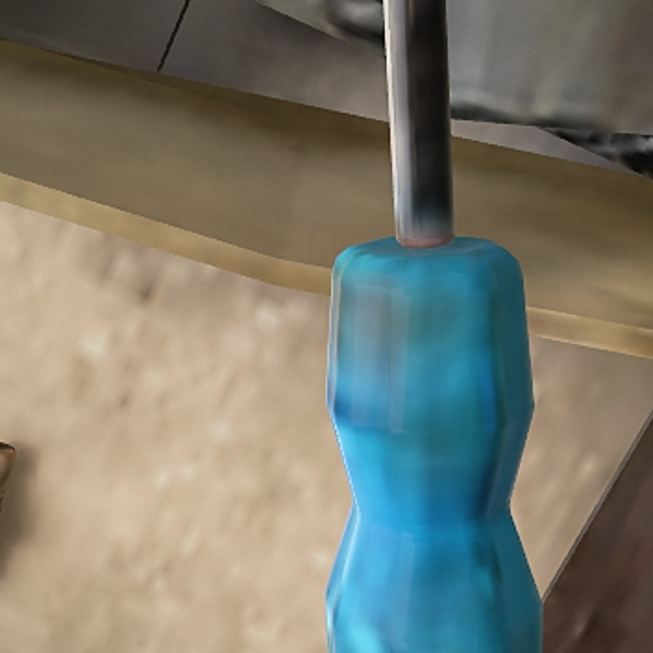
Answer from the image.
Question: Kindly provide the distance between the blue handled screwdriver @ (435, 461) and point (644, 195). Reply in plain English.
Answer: 16.1 centimeters or so.

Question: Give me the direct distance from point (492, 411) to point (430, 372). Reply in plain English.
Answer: Roughly 0.7 centimeters.

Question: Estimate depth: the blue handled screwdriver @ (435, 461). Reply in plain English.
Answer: Close to 12.0 centimeters.

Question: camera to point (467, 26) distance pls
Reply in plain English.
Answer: It's about 20.1 centimeters away.

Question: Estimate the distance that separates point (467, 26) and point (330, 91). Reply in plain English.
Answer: roughly 6.0 centimeters

